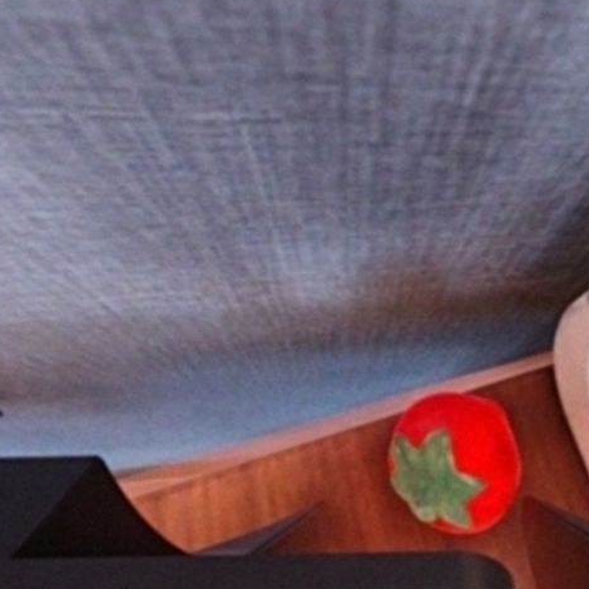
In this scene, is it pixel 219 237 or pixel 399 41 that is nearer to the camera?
pixel 399 41

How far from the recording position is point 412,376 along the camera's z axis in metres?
0.35

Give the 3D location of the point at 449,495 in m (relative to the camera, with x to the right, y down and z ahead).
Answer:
(0.046, 0.055, 0.131)

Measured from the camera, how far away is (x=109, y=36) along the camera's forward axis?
91 millimetres

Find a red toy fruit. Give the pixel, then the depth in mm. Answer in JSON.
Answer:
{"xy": [441, 464], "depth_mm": 132}

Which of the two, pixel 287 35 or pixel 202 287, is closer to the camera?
pixel 287 35

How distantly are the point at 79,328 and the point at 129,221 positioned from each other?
4.07 inches

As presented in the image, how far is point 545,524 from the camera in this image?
11.3 cm

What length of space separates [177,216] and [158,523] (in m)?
0.10

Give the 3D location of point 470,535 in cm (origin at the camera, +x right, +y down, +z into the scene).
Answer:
(6.2, 8.0, 15.7)

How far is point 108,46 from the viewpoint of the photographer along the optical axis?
93mm

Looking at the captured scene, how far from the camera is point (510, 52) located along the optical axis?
0.08 meters

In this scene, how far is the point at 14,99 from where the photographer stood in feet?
0.35

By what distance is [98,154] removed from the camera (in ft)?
0.40

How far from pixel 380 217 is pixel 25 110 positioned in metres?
0.09

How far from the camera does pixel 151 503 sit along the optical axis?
17.5cm

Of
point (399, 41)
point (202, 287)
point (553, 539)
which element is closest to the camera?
point (399, 41)

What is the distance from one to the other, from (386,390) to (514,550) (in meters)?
0.24
